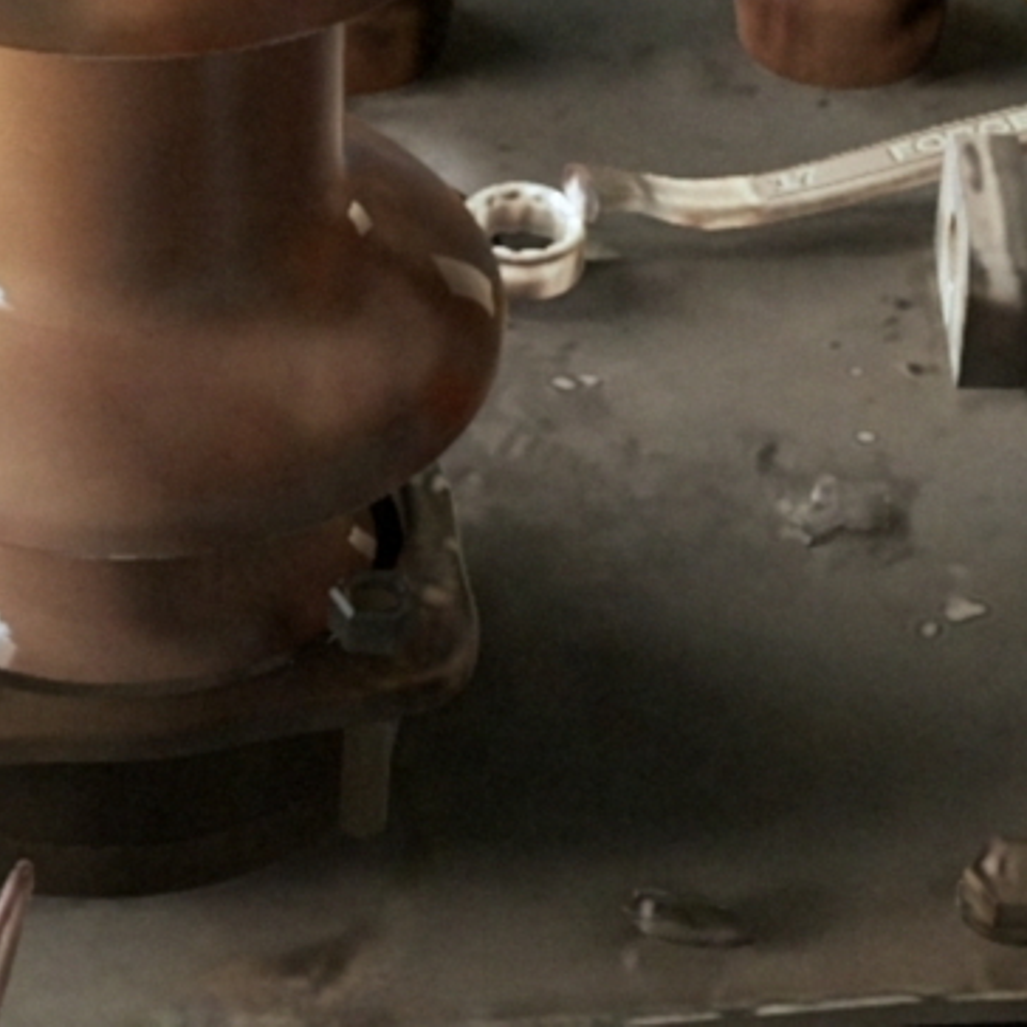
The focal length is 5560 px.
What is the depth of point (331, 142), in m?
0.989
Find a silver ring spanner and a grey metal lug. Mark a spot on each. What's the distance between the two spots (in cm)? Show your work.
Silver ring spanner: pixel (845, 187), depth ≈ 120.8 cm
Grey metal lug: pixel (988, 252), depth ≈ 116.1 cm
Gap across the image ≈ 3.4 cm
Depth gap = 120.8 − 116.1 = 4.7 cm
Straight-line distance = √(gap across the image² + depth gap²) = √(3.4² + 4.7²) = 5.8 cm
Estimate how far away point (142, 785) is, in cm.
100.6
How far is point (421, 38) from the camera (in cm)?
124.3
